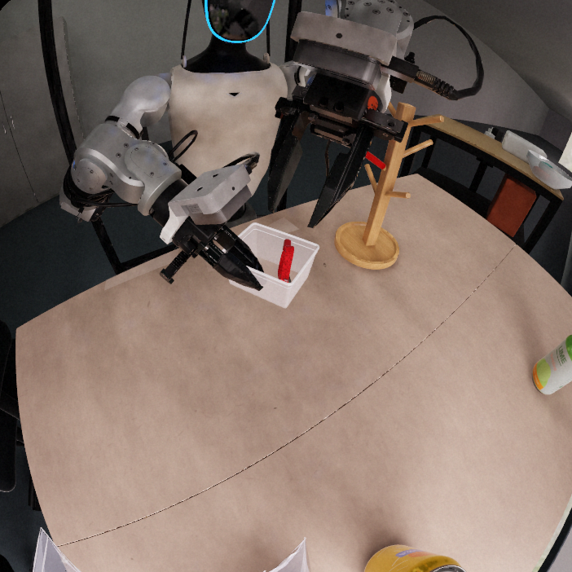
Which lies at a shorter distance from the camera: the wooden tree stand at column 350, row 239 or the spot at pixel column 204, row 303? Return JSON.
=> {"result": "spot at pixel column 204, row 303"}
Does the spot at pixel column 350, row 229 or the spot at pixel column 283, row 178 sit farther from the camera? Return JSON.
=> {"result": "spot at pixel column 350, row 229"}
So how far away from us is the yellow drink can at column 393, row 570 in this picture, in metres? No need to be exact. Return JSON.
=> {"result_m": 0.13}
Need the closer of the spot at pixel column 511, row 333 and the spot at pixel column 261, row 552 to the camera. Return JSON.
=> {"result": "spot at pixel column 261, row 552"}
Which is the far one, the spot at pixel column 462, row 285 or the red keychain at column 287, row 264? Return JSON.
=> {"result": "spot at pixel column 462, row 285"}
